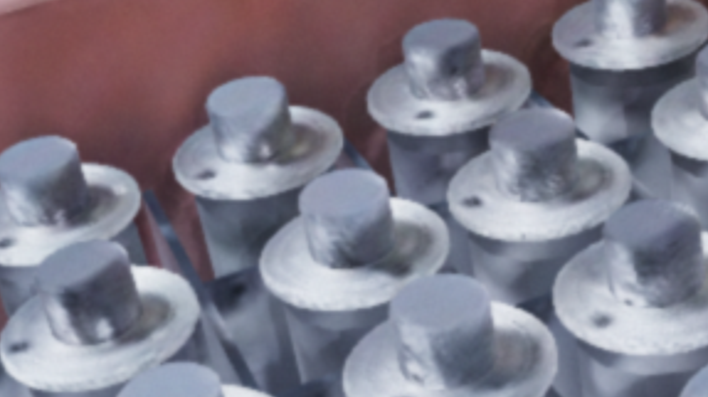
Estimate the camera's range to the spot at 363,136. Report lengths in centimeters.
34.5

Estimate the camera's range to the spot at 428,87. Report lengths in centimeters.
30.8

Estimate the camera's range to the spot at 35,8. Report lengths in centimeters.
30.9

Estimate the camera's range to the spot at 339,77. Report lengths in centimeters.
33.8

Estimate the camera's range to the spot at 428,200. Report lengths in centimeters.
31.5

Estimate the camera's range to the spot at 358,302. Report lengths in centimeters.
25.8

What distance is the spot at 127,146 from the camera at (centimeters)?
32.7

